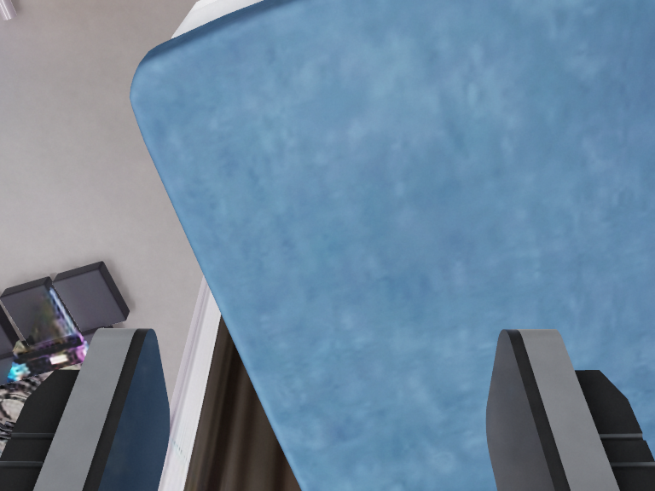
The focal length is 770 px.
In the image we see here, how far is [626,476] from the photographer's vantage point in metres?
0.084

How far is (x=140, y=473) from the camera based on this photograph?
9.5 cm

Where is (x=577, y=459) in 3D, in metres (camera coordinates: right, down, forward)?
(0.027, 0.023, 0.081)

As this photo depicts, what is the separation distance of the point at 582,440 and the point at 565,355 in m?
0.013

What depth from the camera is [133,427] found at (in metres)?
0.092

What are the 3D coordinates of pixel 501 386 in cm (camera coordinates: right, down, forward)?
(2.3, 1.9, 10.2)

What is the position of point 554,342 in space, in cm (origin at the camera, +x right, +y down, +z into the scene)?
(2.8, 1.2, 9.6)

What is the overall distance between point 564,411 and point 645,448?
0.010m

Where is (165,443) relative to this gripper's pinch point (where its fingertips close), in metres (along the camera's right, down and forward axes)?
(-0.023, 0.007, 0.006)

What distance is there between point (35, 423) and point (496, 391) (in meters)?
0.059

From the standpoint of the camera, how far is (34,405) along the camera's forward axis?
0.093 meters

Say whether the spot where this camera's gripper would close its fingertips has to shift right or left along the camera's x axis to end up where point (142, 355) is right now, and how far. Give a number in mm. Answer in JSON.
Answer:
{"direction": "left", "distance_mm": 23}

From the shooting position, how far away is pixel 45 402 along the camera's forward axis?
93mm

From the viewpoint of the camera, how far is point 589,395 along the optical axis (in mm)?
94

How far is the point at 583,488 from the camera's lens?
0.078 m

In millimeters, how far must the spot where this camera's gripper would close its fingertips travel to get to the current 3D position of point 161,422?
23

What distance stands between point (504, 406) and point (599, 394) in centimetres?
1.2

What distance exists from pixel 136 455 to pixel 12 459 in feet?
0.046

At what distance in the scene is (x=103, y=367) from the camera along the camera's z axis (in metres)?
0.093

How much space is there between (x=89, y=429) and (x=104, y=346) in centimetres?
1.3

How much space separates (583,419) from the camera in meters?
0.086
